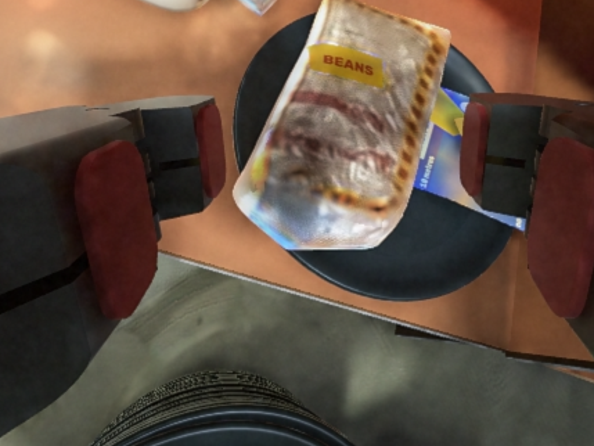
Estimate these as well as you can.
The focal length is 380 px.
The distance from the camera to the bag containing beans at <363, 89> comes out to 24.5 centimetres.
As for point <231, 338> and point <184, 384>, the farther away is point <231, 338>.
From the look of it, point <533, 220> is 8.5 centimetres from the camera.
